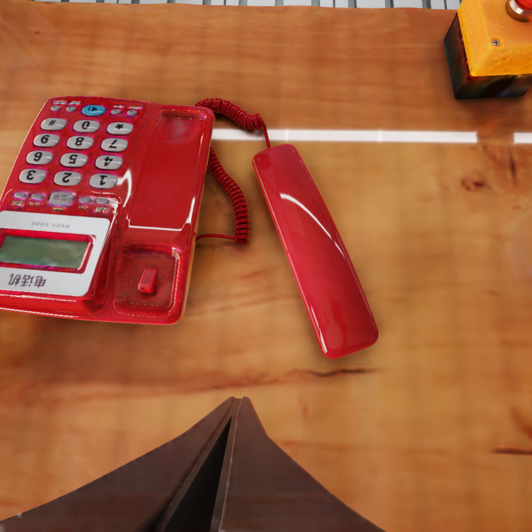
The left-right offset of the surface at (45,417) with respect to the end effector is 175 mm to the left.
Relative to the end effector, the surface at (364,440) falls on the right.
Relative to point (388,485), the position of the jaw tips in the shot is higher.
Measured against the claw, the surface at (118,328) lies left.
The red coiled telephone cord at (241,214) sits 248 mm from the gripper's fingertips.
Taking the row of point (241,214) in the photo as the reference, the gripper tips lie below it.
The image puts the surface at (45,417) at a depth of 309 mm.
